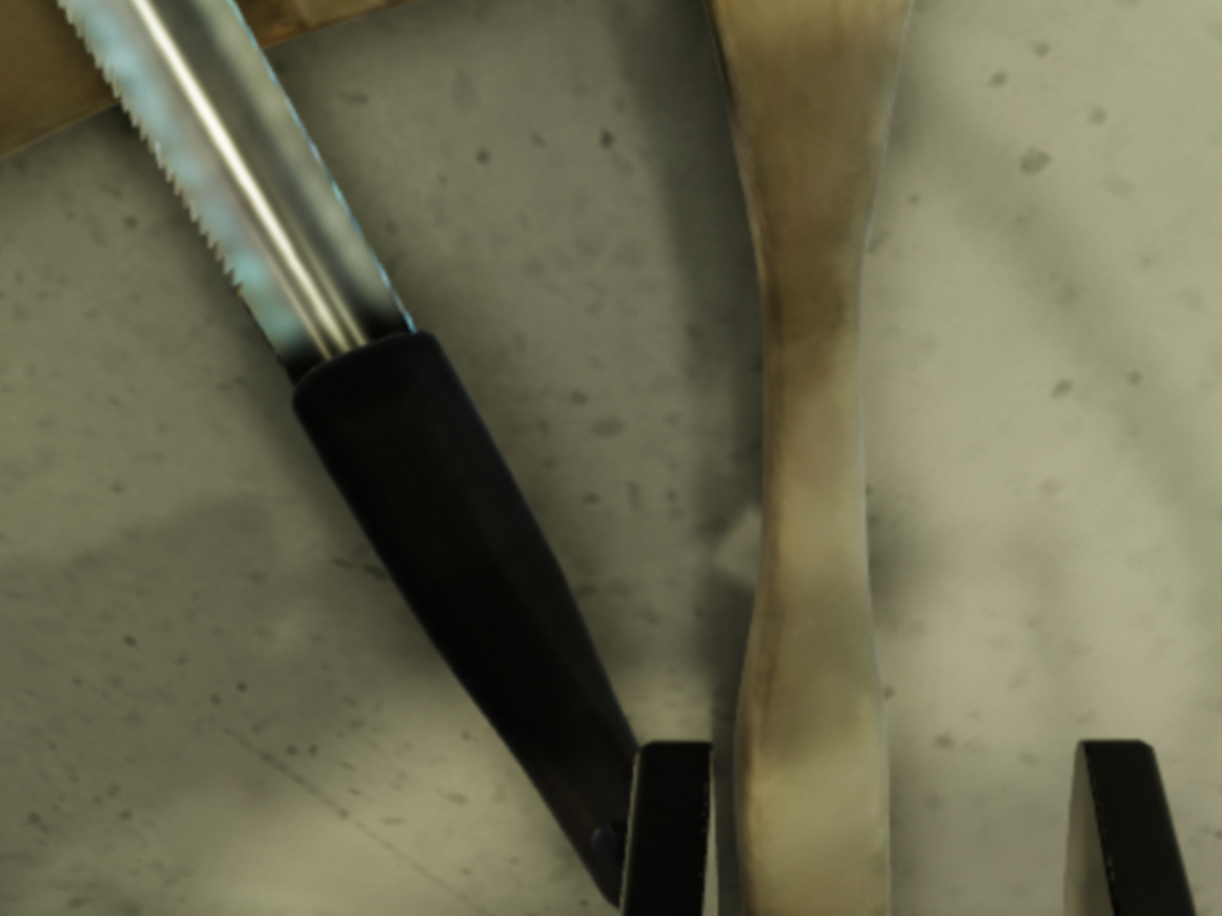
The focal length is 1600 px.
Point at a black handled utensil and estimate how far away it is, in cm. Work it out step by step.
Position in the image: (286, 244)
Opposite edges: (312, 448), (454, 366)
Size in pixels = √((454 - 312)² + (448 - 366)²) = 164 px
Real size ≈ 2.1 cm
Depth = focal length · real size / size in pixels = 1600 · 2.1 / 164 = 20.5 cm
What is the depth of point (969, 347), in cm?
23.1
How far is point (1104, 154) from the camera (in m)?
0.217
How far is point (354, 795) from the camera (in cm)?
27.2
